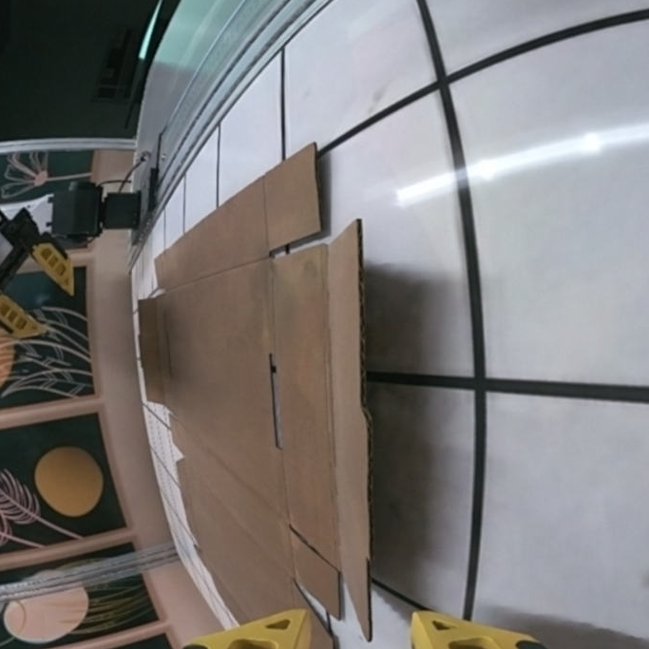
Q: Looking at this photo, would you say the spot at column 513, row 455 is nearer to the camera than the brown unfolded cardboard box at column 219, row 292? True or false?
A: true
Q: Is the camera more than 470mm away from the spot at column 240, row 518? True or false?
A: false
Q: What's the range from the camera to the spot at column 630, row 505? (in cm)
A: 5.7cm
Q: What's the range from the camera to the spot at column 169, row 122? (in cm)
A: 42.1cm
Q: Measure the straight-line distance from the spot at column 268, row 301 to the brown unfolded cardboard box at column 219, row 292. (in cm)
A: 7.8cm
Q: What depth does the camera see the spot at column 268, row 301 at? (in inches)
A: 7.5in
